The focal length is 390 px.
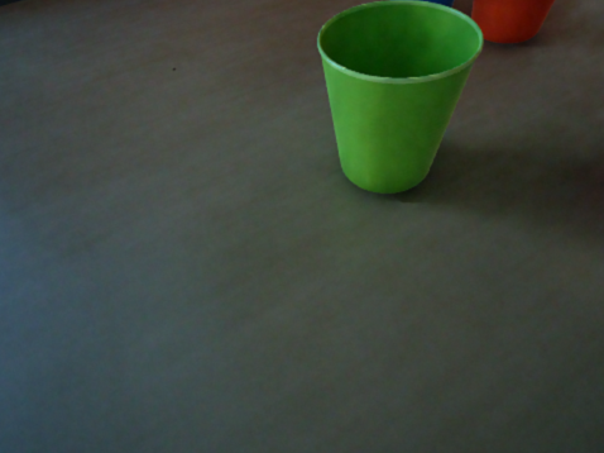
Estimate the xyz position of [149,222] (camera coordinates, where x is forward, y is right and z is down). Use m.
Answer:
(0.235, -0.090, -0.003)

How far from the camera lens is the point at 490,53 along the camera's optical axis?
0.32 metres

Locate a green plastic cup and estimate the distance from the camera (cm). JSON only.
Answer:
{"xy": [396, 108], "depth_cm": 17.5}

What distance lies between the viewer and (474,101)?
0.28 m

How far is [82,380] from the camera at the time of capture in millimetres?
179

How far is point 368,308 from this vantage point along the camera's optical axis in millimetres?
189

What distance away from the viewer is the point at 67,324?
0.20 m

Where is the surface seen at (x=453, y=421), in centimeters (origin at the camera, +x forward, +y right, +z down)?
(15.6, 6.0, 7.7)

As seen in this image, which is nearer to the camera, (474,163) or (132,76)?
(474,163)

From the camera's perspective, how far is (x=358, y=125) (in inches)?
7.58

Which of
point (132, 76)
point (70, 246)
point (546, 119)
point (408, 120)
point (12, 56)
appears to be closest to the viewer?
point (408, 120)

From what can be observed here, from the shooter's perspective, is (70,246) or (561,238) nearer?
(561,238)

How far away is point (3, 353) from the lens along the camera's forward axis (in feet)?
0.63

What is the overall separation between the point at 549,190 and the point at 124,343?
241 mm

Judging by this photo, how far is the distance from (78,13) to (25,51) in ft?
0.27

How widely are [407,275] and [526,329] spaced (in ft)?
0.18

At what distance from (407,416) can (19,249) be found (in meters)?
0.23

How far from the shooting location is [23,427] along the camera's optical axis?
6.66 inches
